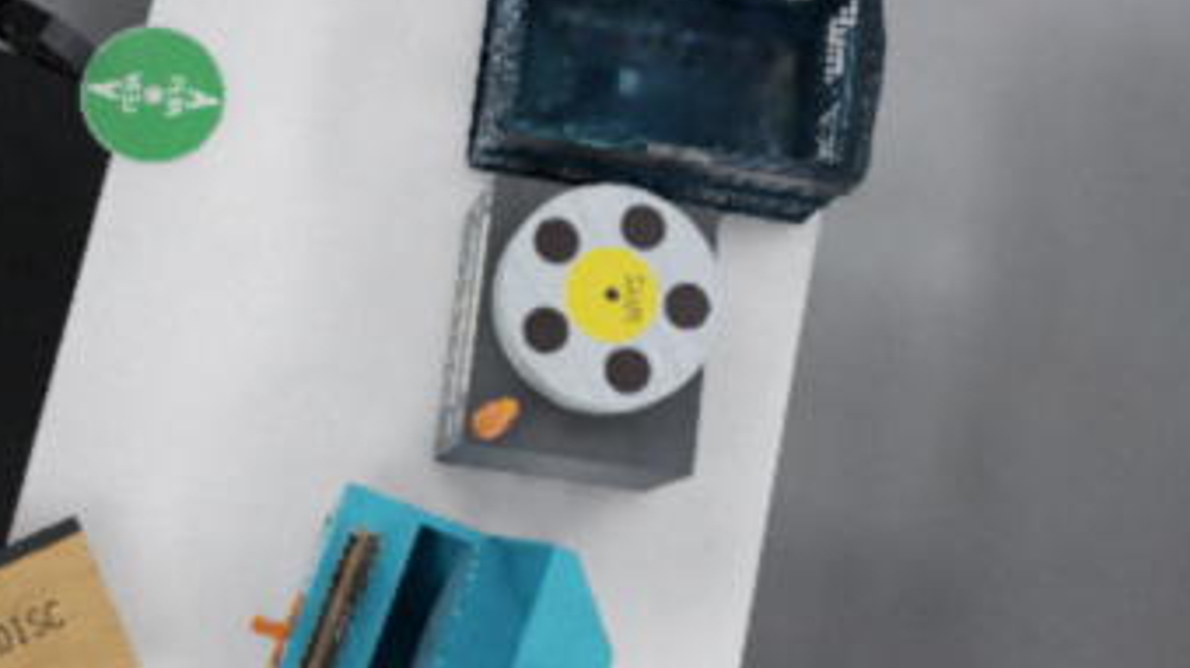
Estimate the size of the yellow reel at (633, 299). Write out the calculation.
Real size ~ 17.4 cm
Opposite edges: (493, 299), (721, 299)
Size in pixels = 721 - 493 = 228 px
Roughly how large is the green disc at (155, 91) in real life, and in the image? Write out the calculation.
Real size ~ 11.7 cm
Opposite edges: (105, 143), (202, 45)
Size in pixels = sqrt((202 - 105)**2 + (143 - 45)**2) = 138 px
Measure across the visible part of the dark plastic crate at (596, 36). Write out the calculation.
Real size ~ 34.7 cm
Opposite edges: (483, 27), (881, 94)
Size in pixels = sqrt((881 - 483)**2 + (94 - 27)**2) = 404 px
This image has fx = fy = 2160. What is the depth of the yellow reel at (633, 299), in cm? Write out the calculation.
Depth = focal length * real size / size in pixels = 2160 * 17.4 / 228 = 164.8 cm
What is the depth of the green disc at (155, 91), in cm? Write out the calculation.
Depth = focal length * real size / size in pixels = 2160 * 11.7 / 138 = 183.1 cm
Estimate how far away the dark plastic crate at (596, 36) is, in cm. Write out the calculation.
Depth = focal length * real size / size in pixels = 2160 * 34.7 / 404 = 185.5 cm
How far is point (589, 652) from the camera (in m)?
1.551
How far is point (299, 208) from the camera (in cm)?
180.6
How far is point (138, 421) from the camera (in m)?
1.745
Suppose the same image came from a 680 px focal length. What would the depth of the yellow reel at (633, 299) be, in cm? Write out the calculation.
Depth = focal length * real size / size in pixels = 680 * 17.4 / 228 = 51.9 cm
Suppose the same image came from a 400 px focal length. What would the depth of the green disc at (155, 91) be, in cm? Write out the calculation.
Depth = focal length * real size / size in pixels = 400 * 11.7 / 138 = 33.9 cm
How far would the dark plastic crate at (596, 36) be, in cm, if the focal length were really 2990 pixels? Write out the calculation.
Depth = focal length * real size / size in pixels = 2990 * 34.7 / 404 = 256.8 cm
